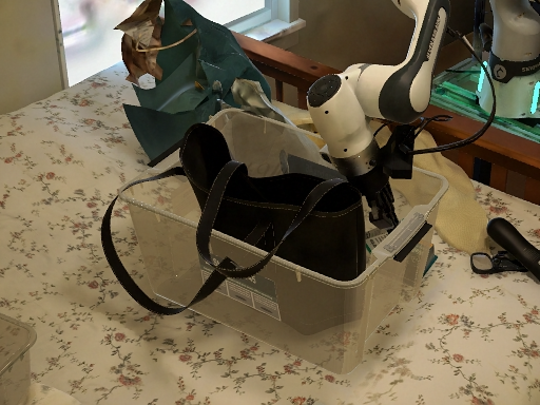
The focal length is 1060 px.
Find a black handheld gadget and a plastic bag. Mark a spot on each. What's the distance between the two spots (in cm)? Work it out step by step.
Black handheld gadget: pixel (508, 238), depth ≈ 216.8 cm
Plastic bag: pixel (246, 95), depth ≈ 223.3 cm
Difference in the image plane ≈ 61.6 cm
Depth difference = 223.3 − 216.8 = 6.5 cm
Straight-line distance = √(difference in the image plane² + depth difference²) = √(61.6² + 6.5²) = 61.9 cm
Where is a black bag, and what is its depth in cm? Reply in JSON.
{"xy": [302, 212], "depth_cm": 184.4}
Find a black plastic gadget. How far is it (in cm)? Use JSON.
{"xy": [487, 265], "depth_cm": 216.9}
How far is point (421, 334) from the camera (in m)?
2.02
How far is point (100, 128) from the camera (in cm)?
268.3
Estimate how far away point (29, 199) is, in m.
2.42
